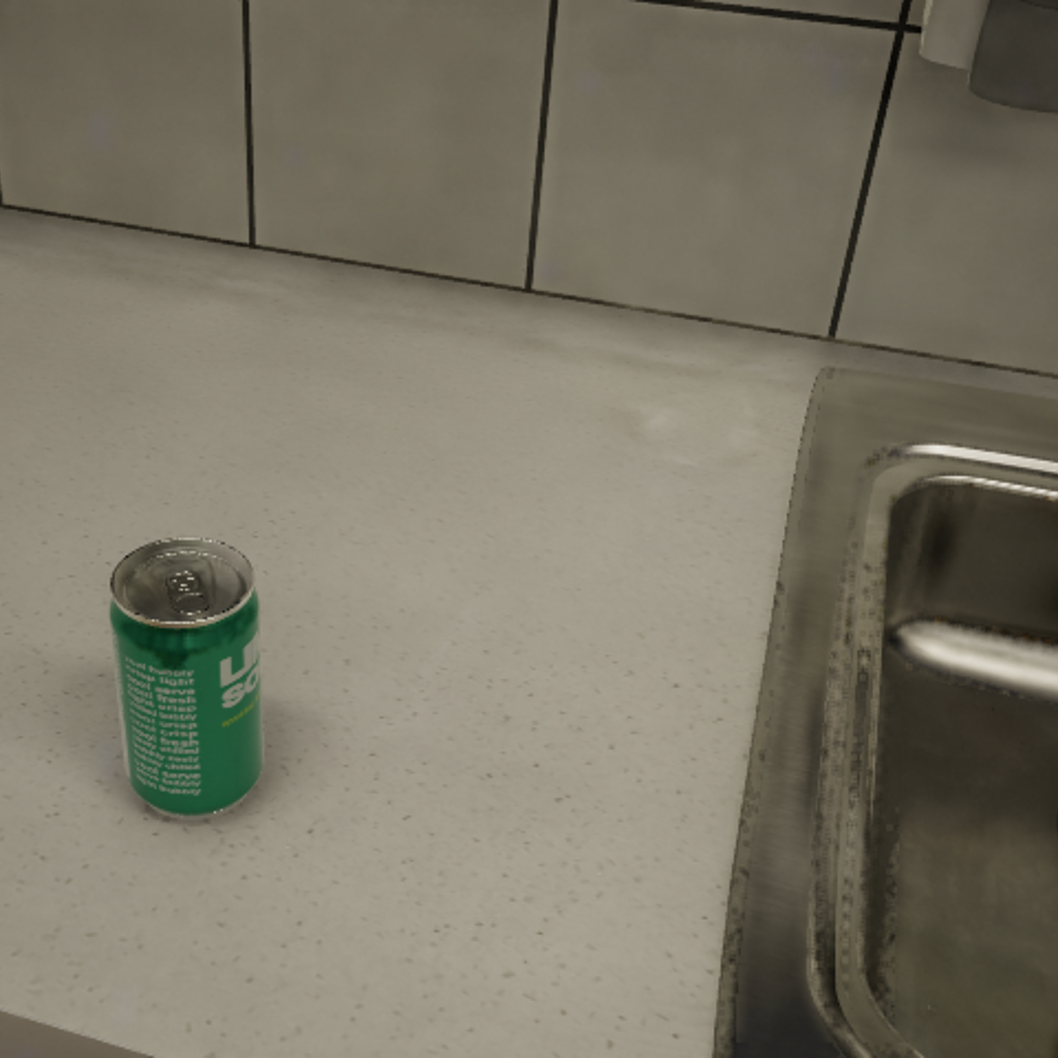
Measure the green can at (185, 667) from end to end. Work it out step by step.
True size ≈ 11.3 cm
Opposite edges: (181, 537), (191, 819)
Apparent size = √((191 − 181)² + (819 − 537)²) = 282 px
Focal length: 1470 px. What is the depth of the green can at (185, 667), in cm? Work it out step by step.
Depth = focal length × true size ÷ apparent size = 1470 × 11.3 ÷ 282 = 58.9 cm
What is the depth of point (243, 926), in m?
0.553
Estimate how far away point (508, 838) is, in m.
0.593
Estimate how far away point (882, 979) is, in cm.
68.9
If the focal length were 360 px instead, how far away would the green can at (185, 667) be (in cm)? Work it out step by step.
Depth = focal length × true size ÷ apparent size = 360 × 11.3 ÷ 282 = 14.4 cm
